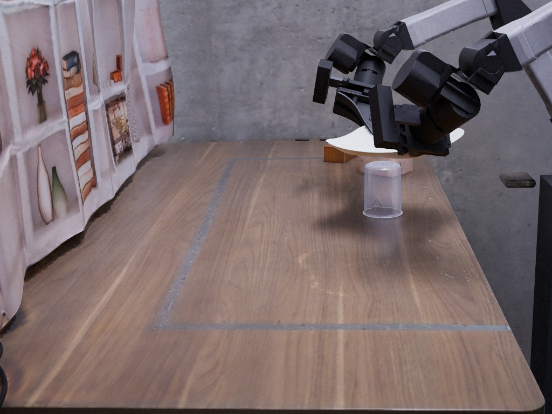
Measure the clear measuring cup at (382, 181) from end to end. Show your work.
Actual span ~ 11.2 cm
Endpoints: (382, 160), (382, 218)
Span in the image = 218 - 160 = 58 px
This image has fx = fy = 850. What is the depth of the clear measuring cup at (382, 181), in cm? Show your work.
Distance = focal length * actual span / span in the image = 850 * 11.2 / 58 = 164.1 cm
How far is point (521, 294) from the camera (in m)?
2.398
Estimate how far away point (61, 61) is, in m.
1.417
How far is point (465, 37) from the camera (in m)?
2.234
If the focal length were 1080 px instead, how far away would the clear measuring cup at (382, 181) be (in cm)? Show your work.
Distance = focal length * actual span / span in the image = 1080 * 11.2 / 58 = 208.6 cm
